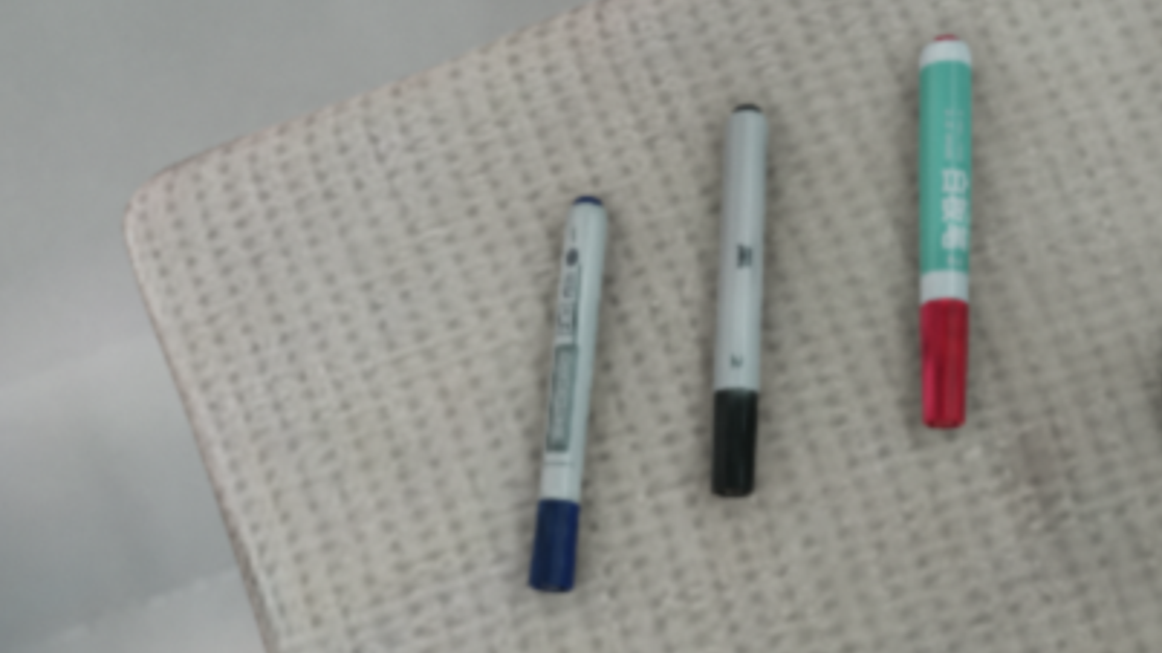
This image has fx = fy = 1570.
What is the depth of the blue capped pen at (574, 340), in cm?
57.3
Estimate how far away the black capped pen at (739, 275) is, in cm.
58.5
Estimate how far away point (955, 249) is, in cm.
54.2
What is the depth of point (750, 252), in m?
0.55
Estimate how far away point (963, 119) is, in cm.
55.2
